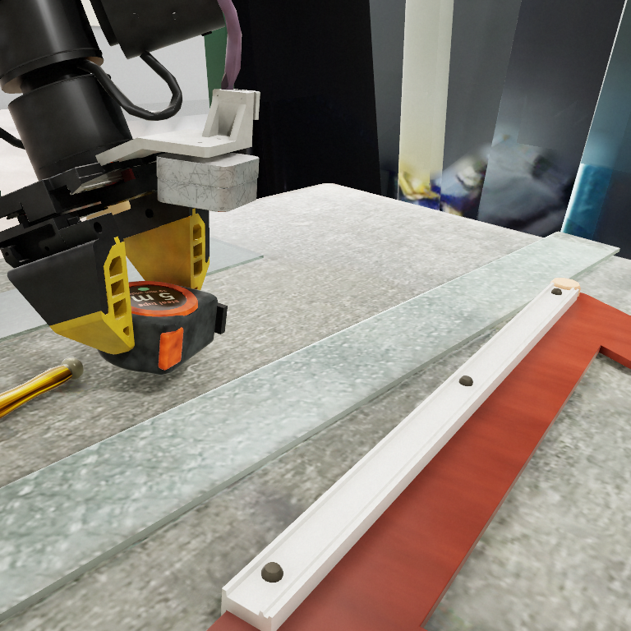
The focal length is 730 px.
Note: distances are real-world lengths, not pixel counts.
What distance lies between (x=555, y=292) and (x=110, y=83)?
14.76 inches

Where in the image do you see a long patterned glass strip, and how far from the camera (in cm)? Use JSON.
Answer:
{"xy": [211, 440], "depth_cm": 37.6}

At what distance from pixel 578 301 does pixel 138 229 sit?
355 millimetres

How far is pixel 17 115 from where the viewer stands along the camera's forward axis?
1.260 ft

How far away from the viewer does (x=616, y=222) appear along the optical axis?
146.8cm

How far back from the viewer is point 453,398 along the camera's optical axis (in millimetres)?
412

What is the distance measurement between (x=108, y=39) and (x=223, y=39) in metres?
1.218

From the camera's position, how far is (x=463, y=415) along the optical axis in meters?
0.396

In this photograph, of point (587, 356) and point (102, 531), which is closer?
point (102, 531)

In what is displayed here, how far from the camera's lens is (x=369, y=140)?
2.003 meters

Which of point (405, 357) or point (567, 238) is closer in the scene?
point (405, 357)

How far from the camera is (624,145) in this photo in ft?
4.713

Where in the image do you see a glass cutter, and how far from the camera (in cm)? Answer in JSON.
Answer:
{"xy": [66, 372], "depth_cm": 41.7}

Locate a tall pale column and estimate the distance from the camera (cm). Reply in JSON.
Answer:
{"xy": [416, 113], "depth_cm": 205.4}

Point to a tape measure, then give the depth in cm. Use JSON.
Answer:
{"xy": [160, 312], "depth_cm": 40.3}

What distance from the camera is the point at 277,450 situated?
373 millimetres

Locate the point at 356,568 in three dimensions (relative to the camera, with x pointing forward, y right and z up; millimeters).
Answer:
(292, 16, -101)

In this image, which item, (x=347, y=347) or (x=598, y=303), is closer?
(x=347, y=347)

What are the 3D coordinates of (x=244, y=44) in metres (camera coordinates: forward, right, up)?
(1.535, -0.150, 0.572)

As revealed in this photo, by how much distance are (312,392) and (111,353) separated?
0.386 ft

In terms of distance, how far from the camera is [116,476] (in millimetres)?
343
